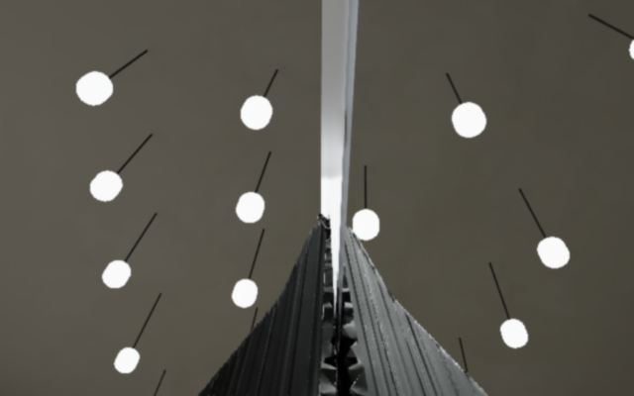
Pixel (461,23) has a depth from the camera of 1.73 m.
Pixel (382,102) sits 1.90 m from the camera.
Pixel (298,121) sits 1.97 m from the camera.
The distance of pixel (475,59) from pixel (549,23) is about 0.26 m.
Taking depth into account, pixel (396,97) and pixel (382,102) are 0.06 m apart.
